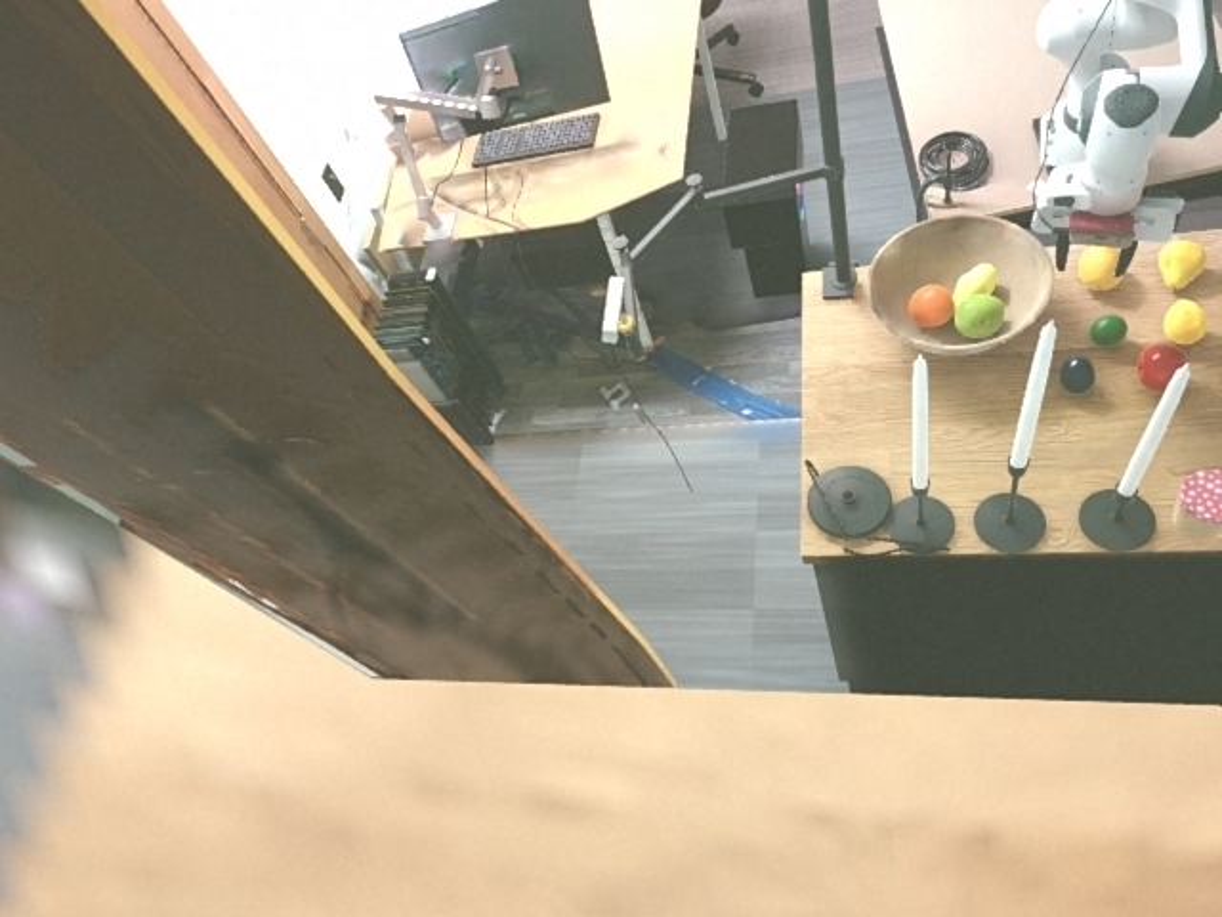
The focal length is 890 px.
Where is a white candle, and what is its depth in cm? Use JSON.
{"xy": [1144, 451], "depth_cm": 124.1}
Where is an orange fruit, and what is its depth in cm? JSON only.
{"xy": [927, 300], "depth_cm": 164.5}
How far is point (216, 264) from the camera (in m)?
1.041
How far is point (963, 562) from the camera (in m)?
1.506
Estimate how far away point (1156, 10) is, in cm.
163.1
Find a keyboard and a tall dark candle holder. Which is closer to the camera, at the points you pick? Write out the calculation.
Keyboard: pixel (514, 148), depth ≈ 261.8 cm
Tall dark candle holder: pixel (1001, 524), depth ≈ 147.6 cm
Depths: 147.6 < 261.8
Closer: tall dark candle holder
